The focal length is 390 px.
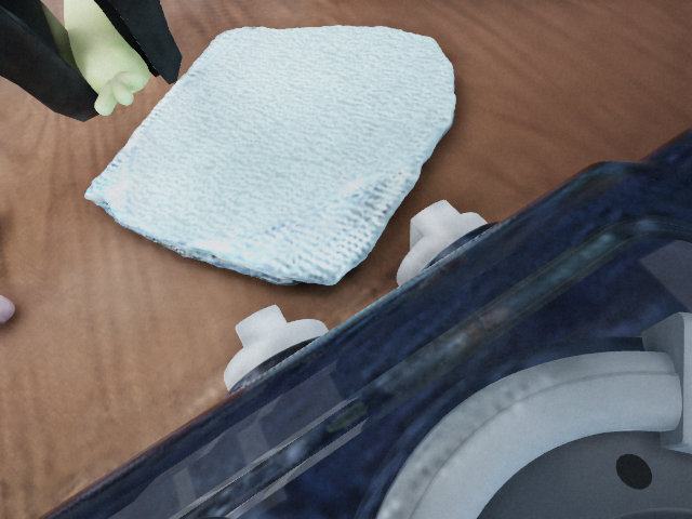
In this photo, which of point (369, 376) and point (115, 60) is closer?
point (369, 376)

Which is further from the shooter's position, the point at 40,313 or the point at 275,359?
the point at 40,313

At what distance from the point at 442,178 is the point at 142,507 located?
0.391 feet

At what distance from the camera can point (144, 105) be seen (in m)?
0.18

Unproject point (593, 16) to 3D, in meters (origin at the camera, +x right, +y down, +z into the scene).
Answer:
(0.101, -0.100, 0.162)

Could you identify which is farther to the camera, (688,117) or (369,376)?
(688,117)

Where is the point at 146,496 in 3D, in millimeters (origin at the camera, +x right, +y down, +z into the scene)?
(-32, 38, 63)

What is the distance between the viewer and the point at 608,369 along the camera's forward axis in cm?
5.2

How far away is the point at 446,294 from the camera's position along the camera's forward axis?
71 millimetres

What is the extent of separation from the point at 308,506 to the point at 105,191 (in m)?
0.14

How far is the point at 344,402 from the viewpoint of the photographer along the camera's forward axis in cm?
6.5

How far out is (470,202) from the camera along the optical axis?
0.424 feet

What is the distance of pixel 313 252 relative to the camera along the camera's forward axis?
0.400ft

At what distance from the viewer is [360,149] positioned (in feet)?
0.46

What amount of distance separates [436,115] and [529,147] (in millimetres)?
34

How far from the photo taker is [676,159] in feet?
0.25

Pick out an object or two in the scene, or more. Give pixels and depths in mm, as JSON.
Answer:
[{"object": "light blue cloth", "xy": [319, 144], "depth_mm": 145}]

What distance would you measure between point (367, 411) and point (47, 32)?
0.12m
